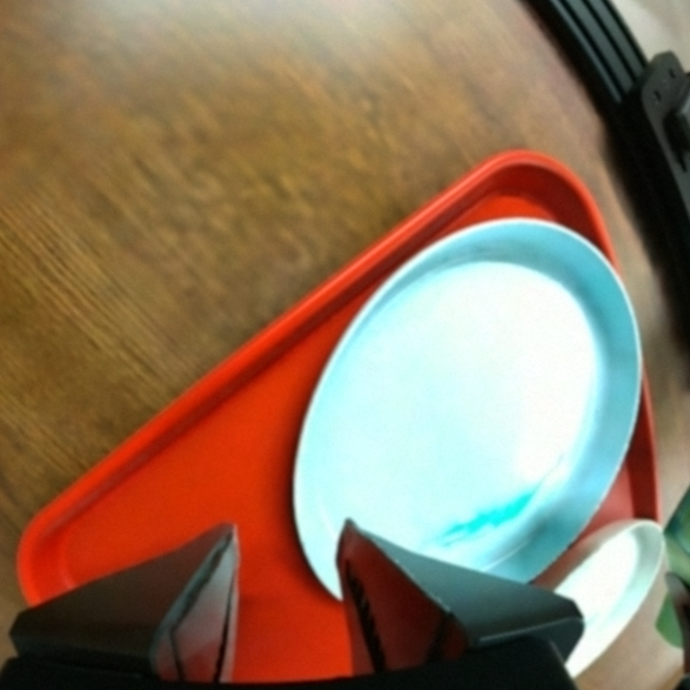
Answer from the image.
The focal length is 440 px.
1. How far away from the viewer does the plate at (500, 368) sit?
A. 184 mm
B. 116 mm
A. 184 mm
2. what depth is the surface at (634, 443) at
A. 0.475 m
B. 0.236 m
B. 0.236 m
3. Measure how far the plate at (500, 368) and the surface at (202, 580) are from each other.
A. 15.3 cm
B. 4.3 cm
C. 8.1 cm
A. 15.3 cm
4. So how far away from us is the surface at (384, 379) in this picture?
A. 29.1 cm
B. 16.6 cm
B. 16.6 cm
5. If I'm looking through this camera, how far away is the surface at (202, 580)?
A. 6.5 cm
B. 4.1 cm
A. 6.5 cm
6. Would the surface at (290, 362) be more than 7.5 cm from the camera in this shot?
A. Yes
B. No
A. Yes
